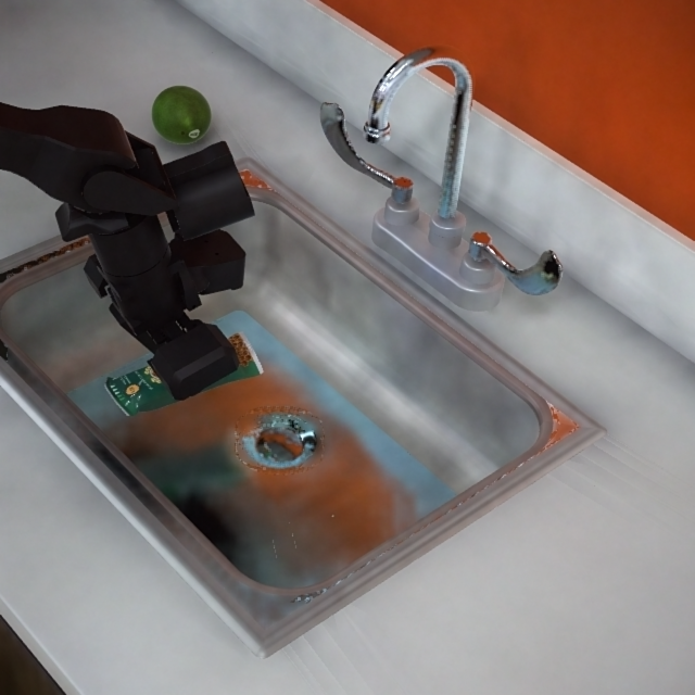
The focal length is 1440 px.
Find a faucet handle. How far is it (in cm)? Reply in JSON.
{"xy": [337, 115], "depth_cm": 132.4}
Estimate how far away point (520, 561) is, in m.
1.078
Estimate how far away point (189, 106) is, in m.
1.410
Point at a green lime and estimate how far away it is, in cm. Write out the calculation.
Location: (178, 111)
Edges: (152, 115), (211, 115)
Size in the image = 211 - 152 = 59 px
Physical size ~ 5.9 cm
Depth = focal length * physical size / size in the image = 1440 * 5.9 / 59 = 144.0 cm
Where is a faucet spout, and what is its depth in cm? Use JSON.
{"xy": [420, 59], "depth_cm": 114.7}
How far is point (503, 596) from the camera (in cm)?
105.3
